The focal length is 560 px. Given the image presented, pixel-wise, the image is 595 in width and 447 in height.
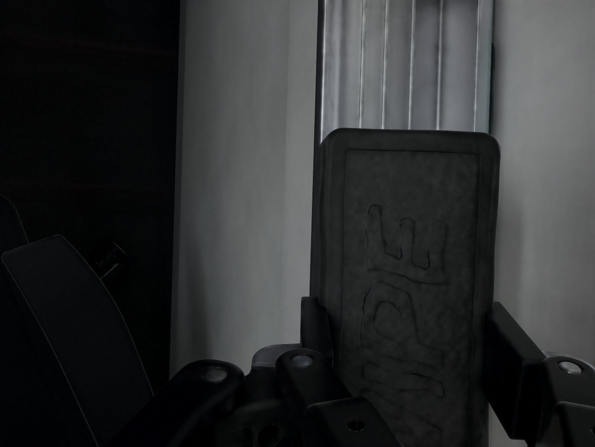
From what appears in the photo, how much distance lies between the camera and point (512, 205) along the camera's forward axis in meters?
0.229

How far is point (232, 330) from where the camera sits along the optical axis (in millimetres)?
758

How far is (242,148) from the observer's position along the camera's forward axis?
2.402 ft

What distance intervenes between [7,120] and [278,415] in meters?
1.268

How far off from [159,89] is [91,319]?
0.782 metres

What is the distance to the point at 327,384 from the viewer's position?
0.112 meters

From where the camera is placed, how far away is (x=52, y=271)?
0.633 m

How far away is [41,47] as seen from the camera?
1.214 metres

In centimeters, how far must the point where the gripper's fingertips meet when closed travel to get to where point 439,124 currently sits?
13.2

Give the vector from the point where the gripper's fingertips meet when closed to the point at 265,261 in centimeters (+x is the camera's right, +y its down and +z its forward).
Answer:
(-6.6, 1.2, 45.4)

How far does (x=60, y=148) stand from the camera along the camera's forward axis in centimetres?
123.1

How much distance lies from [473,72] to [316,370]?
178 mm

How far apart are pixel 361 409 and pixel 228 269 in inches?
27.68

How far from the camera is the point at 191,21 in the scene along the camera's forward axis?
1.145 metres

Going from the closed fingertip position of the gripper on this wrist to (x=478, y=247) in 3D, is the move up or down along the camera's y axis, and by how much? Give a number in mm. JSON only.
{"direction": "up", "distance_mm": 24}

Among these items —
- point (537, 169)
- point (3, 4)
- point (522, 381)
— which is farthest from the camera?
point (3, 4)

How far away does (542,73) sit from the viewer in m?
0.216

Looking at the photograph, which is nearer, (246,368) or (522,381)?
(522,381)

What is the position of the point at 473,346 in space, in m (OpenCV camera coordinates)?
(0.049, 0.034, 0.156)

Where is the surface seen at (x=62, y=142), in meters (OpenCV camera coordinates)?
(-0.519, -0.179, 1.232)

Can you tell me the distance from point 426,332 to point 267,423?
2.36 inches

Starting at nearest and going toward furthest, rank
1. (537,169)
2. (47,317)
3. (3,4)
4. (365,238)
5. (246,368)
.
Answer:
(365,238) < (537,169) < (47,317) < (246,368) < (3,4)

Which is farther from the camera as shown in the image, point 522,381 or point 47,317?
point 47,317

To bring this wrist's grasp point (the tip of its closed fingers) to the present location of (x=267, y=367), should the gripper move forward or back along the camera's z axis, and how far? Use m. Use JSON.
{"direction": "back", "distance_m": 0.040}

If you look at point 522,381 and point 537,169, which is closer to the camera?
point 522,381

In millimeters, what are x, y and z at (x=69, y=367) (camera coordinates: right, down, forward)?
(-265, 167, 650)

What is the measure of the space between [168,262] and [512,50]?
1.167 meters
